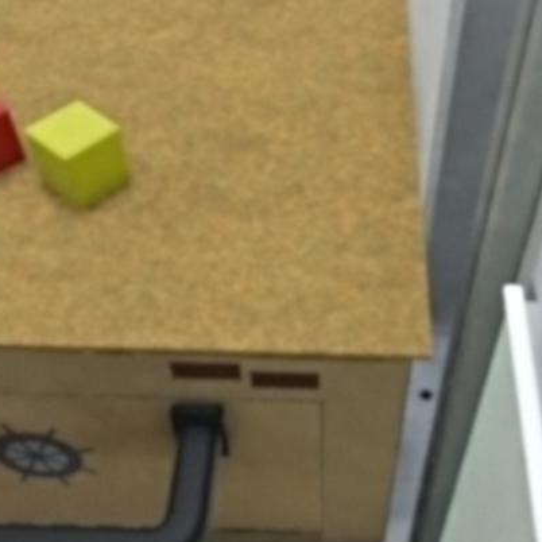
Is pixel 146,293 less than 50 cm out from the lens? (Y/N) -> Y.
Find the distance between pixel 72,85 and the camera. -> 51.3 cm.
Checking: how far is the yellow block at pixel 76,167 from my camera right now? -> 41.3 cm.
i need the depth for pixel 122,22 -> 56.4 cm.
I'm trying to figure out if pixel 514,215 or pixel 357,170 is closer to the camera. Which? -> Pixel 514,215.
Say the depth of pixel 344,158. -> 45.3 cm.
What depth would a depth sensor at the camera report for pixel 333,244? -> 40.5 cm.
